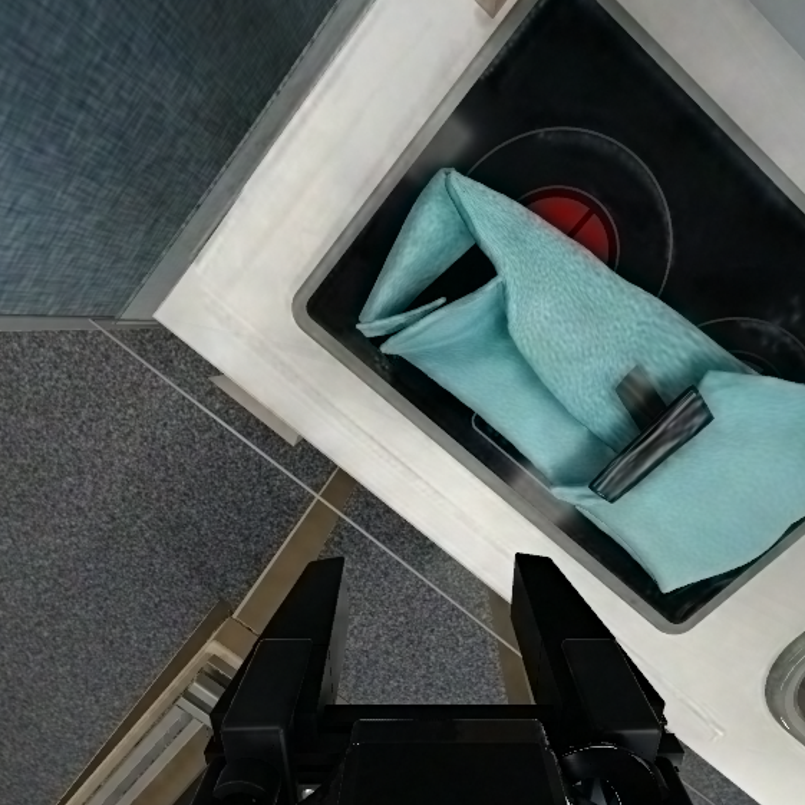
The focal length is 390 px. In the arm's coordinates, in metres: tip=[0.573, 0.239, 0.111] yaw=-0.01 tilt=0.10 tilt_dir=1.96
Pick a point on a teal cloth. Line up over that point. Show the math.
Teal cloth: pixel (563, 337)
Going straight down, the gripper lands at: (436, 490)
Offset right in the picture ≈ 0.054 m
Offset up in the picture ≈ 0.082 m
Picture right, in the arm's axes = (cos(yaw), sin(yaw)) = (cos(-0.01), sin(-0.01)) = (1.000, -0.010)
Picture up, in the arm's axes = (-sin(yaw), cos(yaw)) = (0.010, 1.000)
Move = offset right × picture right + offset up × picture up = 0.054 × (1.000, -0.010) + 0.082 × (0.010, 1.000) = (0.055, 0.081) m
Target = tip + move = (0.573, 0.239) + (0.055, 0.081) = (0.628, 0.320) m
Distance to move = √(0.055² + 0.081²) = 0.098 m
Lined up before moving (within 0.02 m)? 0.098 ≥ 0.02, so no
